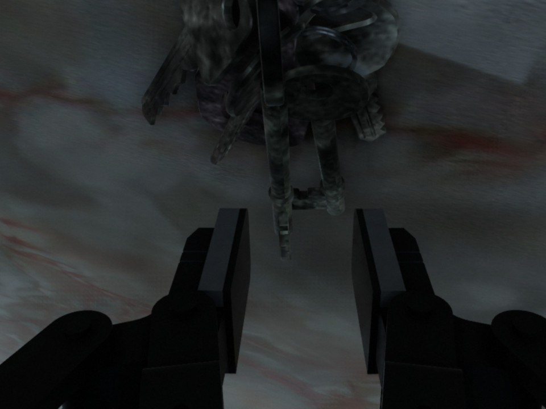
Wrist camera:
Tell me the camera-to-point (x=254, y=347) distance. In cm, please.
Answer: 39.8 centimeters
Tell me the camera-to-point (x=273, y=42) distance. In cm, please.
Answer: 11.3 centimeters
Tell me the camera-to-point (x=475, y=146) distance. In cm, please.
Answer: 16.5 centimeters
